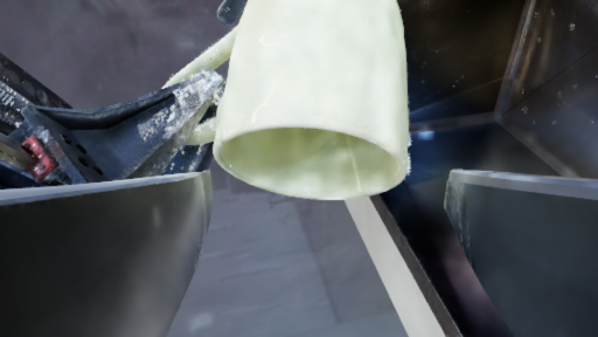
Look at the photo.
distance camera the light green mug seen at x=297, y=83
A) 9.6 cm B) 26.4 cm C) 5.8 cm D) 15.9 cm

D

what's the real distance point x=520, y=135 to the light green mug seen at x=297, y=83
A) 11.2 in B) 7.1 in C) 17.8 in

C

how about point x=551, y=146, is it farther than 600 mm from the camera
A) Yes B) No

B

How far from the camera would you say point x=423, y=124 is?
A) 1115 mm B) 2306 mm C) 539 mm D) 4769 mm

C

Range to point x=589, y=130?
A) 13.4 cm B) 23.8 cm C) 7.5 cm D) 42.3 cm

D

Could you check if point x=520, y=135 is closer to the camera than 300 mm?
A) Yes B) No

B

